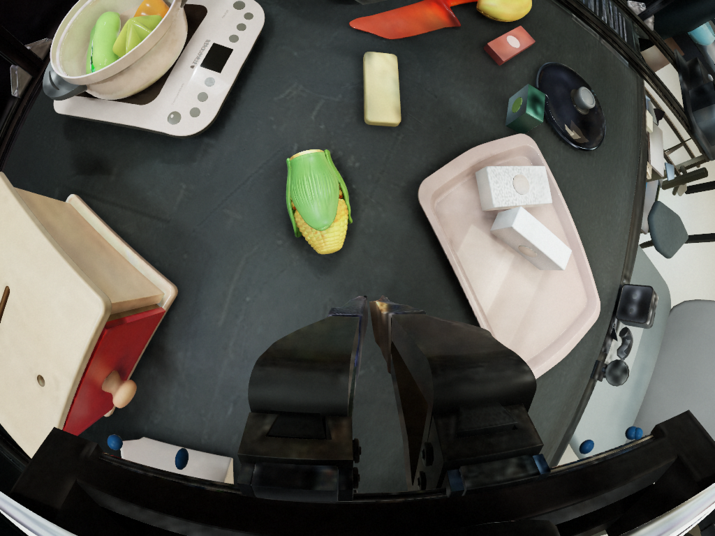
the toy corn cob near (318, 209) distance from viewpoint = 216 millimeters.
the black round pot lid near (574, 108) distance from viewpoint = 287 millimeters.
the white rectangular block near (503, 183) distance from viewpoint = 262 millimeters.
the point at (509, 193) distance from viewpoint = 263 millimeters.
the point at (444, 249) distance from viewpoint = 264 millimeters.
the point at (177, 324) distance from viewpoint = 244 millimeters.
